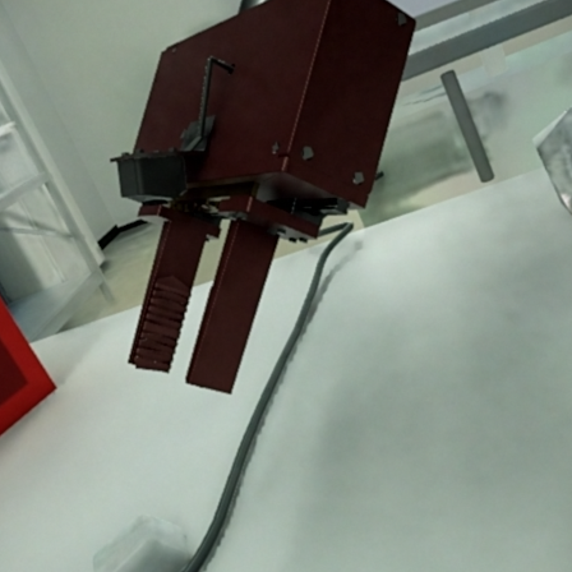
From point 539,7, how far is the small pale block located at 144,563? Round it. -> 56 cm.
Judge whether the small pale block located at 144,563 lies more than 20 cm away from the camera. (Y/N) -> Y.
What depth would a depth sensor at the camera report for point 358,517? Round it. -> 34 cm.
